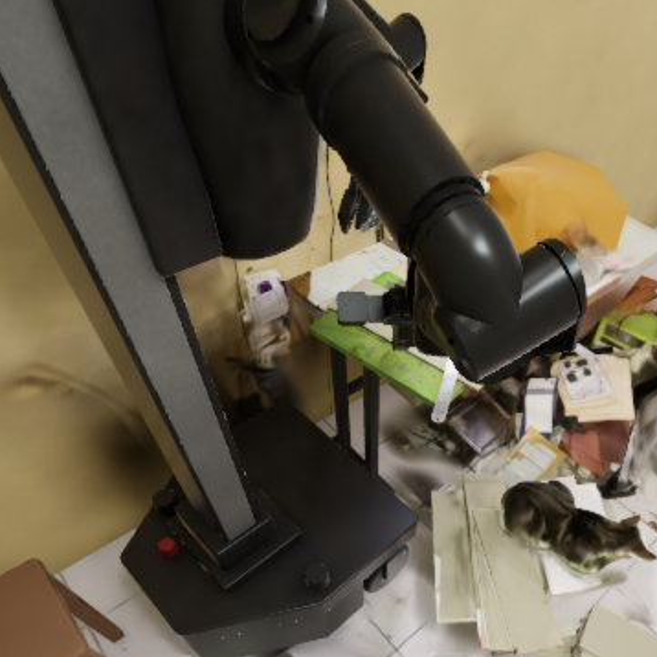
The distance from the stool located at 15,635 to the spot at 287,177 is 972 millimetres.
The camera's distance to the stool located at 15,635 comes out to 989 millimetres.
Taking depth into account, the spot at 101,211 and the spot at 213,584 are 851 millimetres apart.
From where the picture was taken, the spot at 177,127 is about 673 millimetres away.
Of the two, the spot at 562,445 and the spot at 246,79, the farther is the spot at 562,445.
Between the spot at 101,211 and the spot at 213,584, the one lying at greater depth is the spot at 213,584.
